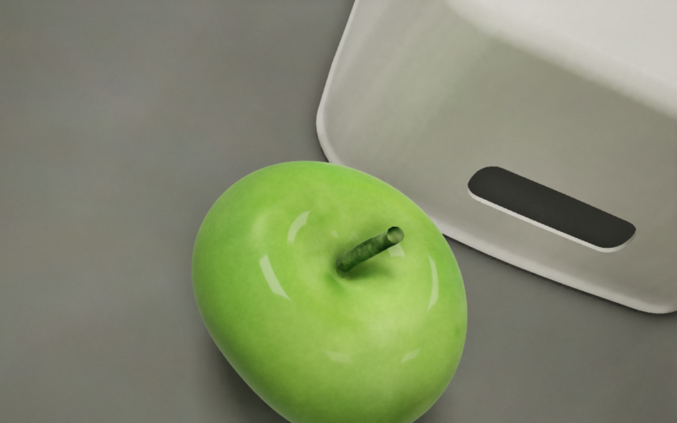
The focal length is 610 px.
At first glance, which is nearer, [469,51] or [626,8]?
[469,51]

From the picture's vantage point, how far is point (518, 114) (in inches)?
8.42

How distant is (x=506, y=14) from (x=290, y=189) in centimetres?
9.6

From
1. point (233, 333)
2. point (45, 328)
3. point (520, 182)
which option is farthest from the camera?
point (520, 182)

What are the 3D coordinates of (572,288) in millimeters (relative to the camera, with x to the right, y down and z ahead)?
(103, 34, 267)

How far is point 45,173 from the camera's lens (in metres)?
0.214

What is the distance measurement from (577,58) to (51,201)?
0.600ft

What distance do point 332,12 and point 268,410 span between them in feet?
0.699

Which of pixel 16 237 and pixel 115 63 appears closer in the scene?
pixel 16 237

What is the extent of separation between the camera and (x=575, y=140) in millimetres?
218

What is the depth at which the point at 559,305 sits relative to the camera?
0.259 metres

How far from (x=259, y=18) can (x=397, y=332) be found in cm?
20.7

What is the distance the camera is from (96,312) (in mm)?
193

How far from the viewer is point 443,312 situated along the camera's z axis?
150mm

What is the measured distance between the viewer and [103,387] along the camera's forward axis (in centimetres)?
18.1

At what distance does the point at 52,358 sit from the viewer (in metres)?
0.181

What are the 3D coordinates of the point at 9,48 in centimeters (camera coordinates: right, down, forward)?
(-13.0, -6.4, 23.9)
